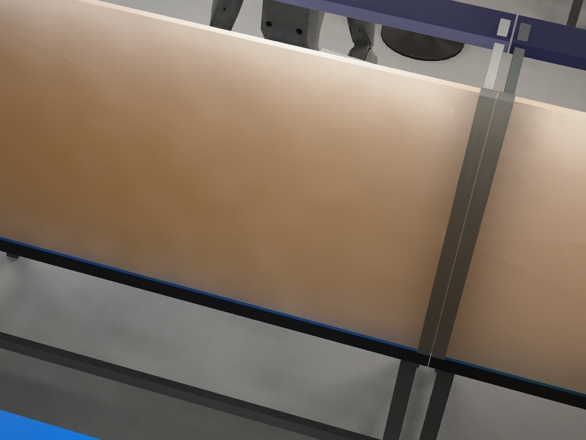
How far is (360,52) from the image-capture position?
416.4 centimetres

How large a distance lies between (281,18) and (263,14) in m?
0.072

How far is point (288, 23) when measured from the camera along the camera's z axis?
4.041 meters

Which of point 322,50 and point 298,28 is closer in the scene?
point 322,50

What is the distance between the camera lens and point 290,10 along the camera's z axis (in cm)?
400.1

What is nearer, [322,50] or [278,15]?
[322,50]

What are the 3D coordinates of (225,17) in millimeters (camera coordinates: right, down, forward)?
(-255, -760, 4056)

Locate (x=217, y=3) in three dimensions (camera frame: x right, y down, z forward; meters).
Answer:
(-0.281, -0.807, 4.033)

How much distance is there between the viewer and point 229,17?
405.2 cm

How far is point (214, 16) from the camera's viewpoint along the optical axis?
4059 millimetres

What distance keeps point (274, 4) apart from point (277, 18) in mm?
54

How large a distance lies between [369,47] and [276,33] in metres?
0.377

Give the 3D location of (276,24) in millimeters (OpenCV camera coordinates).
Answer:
(-61, -735, 4059)

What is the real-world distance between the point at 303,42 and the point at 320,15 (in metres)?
0.169

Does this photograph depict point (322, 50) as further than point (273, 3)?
No

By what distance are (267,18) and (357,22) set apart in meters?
0.342

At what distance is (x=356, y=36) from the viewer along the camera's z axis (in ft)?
13.642

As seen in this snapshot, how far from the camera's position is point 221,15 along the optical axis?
4.056 m

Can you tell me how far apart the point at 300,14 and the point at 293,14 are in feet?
0.090

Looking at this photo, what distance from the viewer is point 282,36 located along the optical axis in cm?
409.5

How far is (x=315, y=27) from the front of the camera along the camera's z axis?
416.4 centimetres
